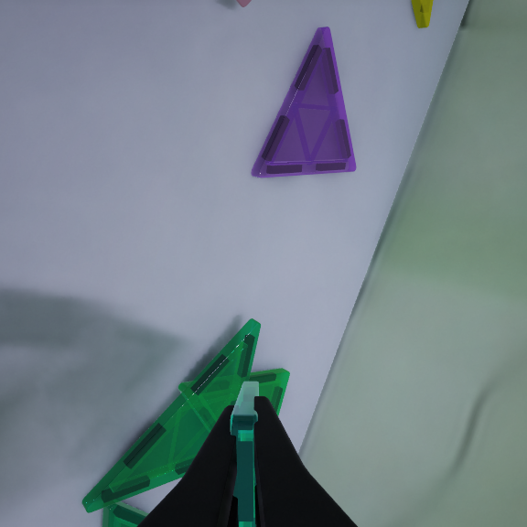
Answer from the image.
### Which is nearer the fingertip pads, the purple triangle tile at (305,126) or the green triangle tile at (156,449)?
the green triangle tile

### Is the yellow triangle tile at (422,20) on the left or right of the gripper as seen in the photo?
right

